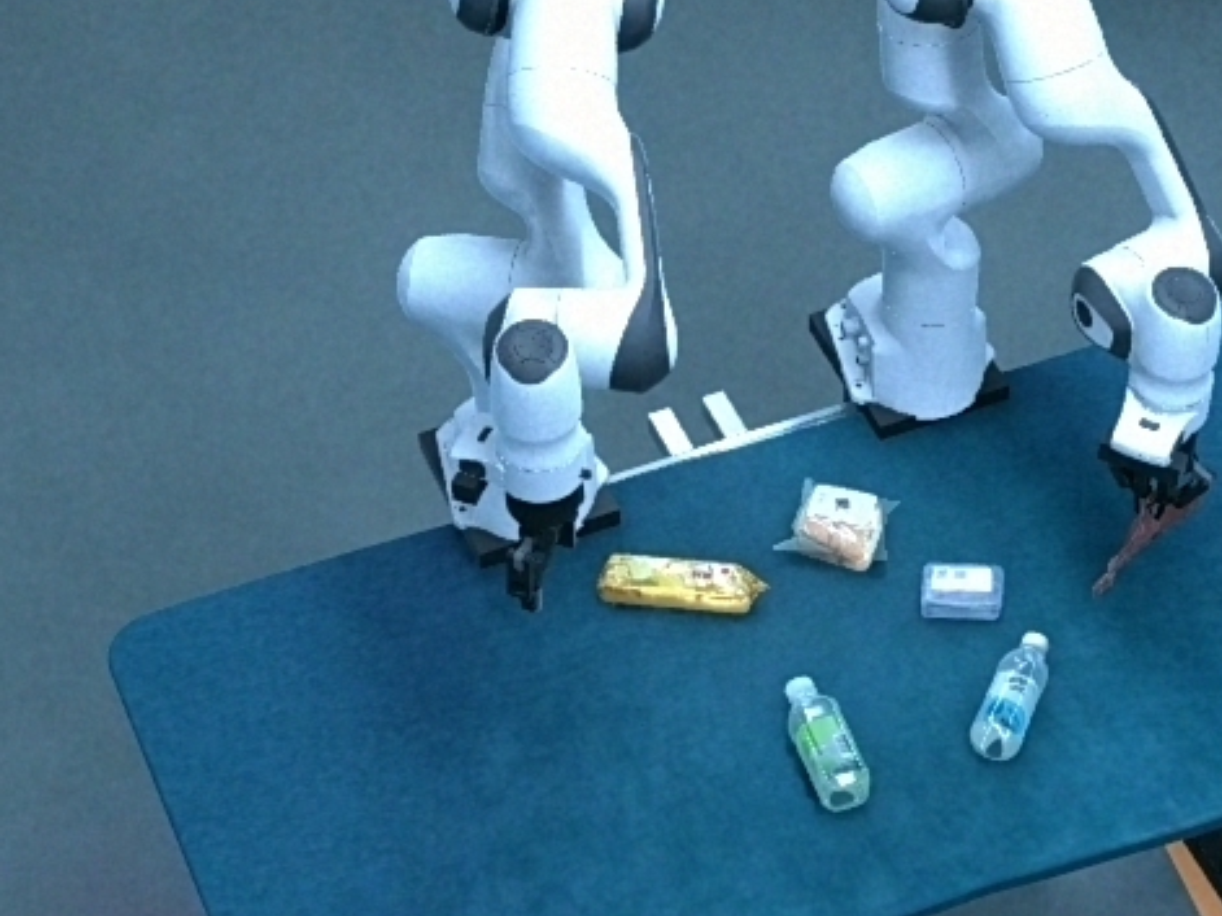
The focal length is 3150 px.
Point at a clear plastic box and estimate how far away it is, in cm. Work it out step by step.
Position in the image: (961, 595)
Edge pixels: (921, 588), (1001, 592)
Size in pixels = √((1001 - 921)² + (592 - 588)²) = 80 px
Actual size ≈ 8.9 cm
Distance = focal length × actual size / size in pixels = 3150 × 8.9 / 80 = 350.4 cm
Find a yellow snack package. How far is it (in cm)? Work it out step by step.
Position in the image: (678, 577)
Edge pixels: (599, 577), (762, 590)
Size in pixels = √((762 - 599)² + (590 - 577)²) = 164 px
Actual size ≈ 18.2 cm
Distance = focal length × actual size / size in pixels = 3150 × 18.2 / 164 = 349.6 cm
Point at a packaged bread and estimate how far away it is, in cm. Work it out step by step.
Position in the image: (834, 538)
Edge pixels: (796, 514), (884, 537)
Size in pixels = √((884 - 796)² + (537 - 514)²) = 91 px
Actual size ≈ 11.0 cm
Distance = focal length × actual size / size in pixels = 3150 × 11.0 / 91 = 380.8 cm
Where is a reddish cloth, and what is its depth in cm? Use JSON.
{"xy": [1137, 541], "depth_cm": 345.8}
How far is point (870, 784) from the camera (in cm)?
337.8
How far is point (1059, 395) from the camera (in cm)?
377.0
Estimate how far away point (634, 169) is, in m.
3.098
